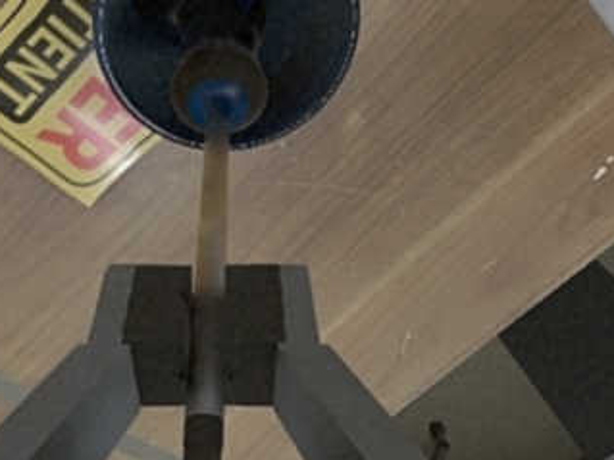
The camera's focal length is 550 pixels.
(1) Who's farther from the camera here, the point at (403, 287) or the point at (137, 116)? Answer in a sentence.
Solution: Between the point at (403, 287) and the point at (137, 116), the one lying at greater depth is the point at (403, 287).
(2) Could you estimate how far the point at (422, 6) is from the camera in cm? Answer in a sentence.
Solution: The picture puts the point at (422, 6) at a depth of 27.8 centimetres.
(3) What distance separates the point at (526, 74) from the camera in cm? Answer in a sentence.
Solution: The point at (526, 74) has a depth from the camera of 32.0 centimetres.
